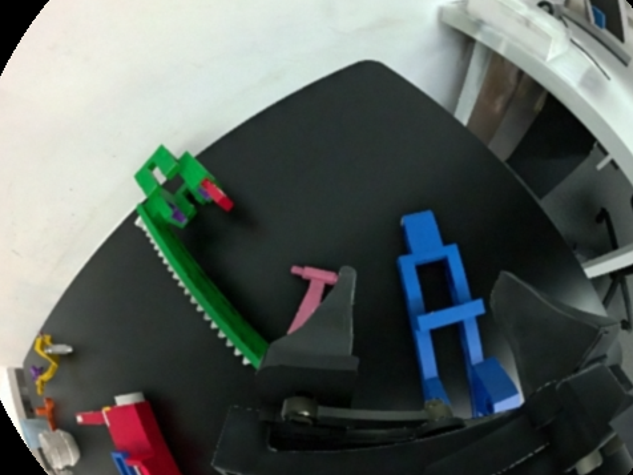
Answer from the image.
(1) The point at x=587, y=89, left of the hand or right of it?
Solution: Right, no doubt.
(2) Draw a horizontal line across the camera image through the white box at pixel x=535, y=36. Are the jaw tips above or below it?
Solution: In the camera image, the jaw tips are below the white box at pixel x=535, y=36.
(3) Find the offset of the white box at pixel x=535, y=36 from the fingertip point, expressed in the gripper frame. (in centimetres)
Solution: 21.8 cm to the right, 24.4 cm up and 20.7 cm forward, gripper frame.
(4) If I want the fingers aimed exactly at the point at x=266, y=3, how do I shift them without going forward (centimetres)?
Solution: 13.4 cm to the left and 23.0 cm up.
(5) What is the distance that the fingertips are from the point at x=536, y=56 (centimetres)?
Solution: About 37.9 cm straight-line.
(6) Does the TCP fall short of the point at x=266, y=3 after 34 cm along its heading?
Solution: no
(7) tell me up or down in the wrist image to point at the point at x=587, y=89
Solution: Shift up, then it points at the point at x=587, y=89.
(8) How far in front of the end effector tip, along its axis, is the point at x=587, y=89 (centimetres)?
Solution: Roughly 17.8 cm.
